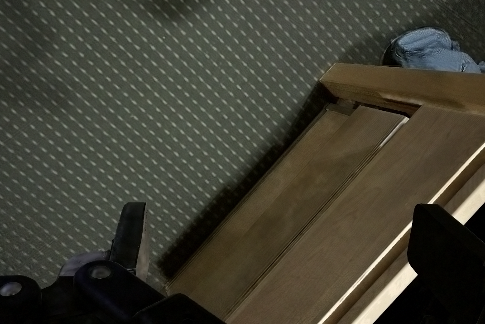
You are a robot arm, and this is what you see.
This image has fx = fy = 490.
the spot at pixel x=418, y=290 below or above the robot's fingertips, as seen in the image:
below
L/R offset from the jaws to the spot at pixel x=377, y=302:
18 cm right
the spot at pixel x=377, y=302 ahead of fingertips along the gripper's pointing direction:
30 cm
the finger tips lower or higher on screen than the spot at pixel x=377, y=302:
higher
